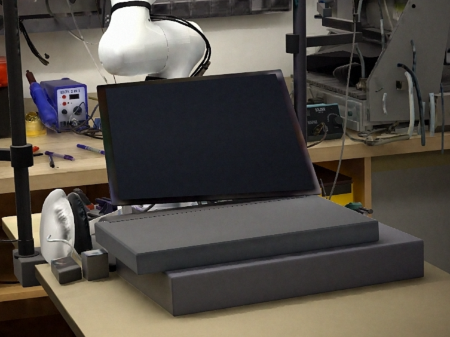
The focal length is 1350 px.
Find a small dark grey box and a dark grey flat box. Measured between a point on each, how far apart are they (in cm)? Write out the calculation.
Small dark grey box: at (100, 264), depth ≈ 245.7 cm
Dark grey flat box: at (396, 262), depth ≈ 233.0 cm
Gap in the image plane ≈ 51.5 cm
Depth gap = 245.7 - 233.0 = 12.7 cm
Straight-line distance = √(gap in the image plane² + depth gap²) = √(51.5² + 12.7²) = 53.0 cm
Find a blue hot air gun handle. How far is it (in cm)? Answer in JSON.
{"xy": [44, 116], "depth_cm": 377.6}
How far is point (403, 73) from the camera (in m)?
3.609
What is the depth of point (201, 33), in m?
2.860
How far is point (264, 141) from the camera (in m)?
2.577
